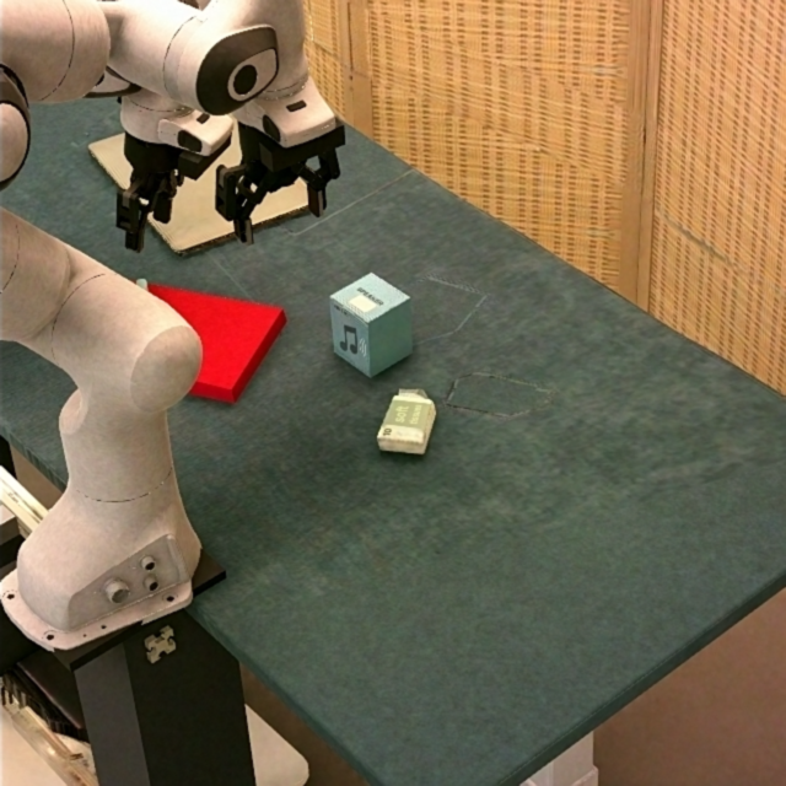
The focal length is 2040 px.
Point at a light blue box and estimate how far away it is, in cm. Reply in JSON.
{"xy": [356, 333], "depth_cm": 246.0}
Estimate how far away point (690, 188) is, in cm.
332.2
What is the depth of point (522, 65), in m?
3.378
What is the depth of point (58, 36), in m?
1.826
